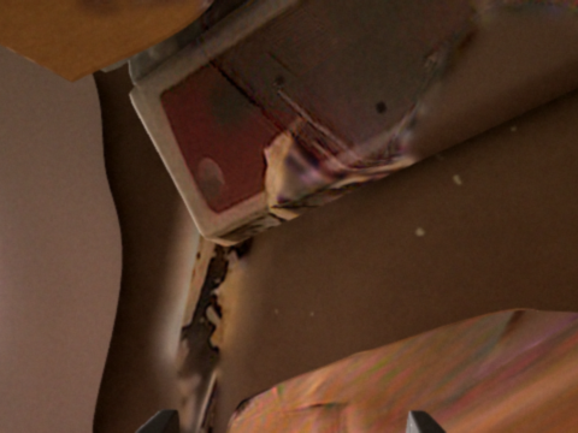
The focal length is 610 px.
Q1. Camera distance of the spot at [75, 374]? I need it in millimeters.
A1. Approximately 368 millimeters.

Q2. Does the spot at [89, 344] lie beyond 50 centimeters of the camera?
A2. no

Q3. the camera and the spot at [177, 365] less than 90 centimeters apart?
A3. yes

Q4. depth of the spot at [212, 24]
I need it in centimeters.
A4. The spot at [212, 24] sits about 34.4 centimeters away.

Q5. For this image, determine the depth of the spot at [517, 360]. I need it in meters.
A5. Roughly 0.191 meters from the viewpoint.

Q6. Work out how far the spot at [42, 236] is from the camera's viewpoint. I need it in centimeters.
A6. 35.3 centimeters from the camera.

